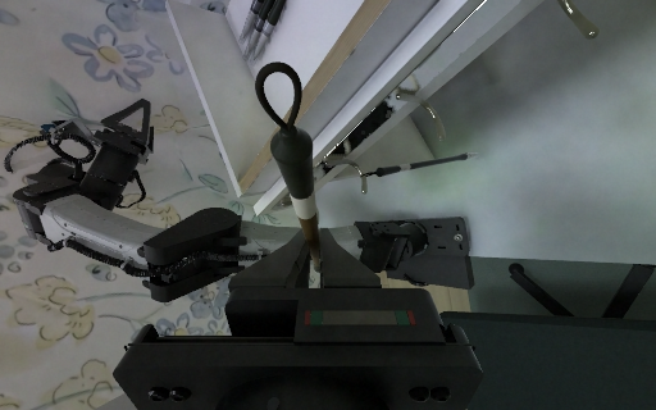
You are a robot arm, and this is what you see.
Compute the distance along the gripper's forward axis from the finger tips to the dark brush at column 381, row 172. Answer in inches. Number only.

3.8

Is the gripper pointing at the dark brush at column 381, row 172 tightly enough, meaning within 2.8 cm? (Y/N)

N.

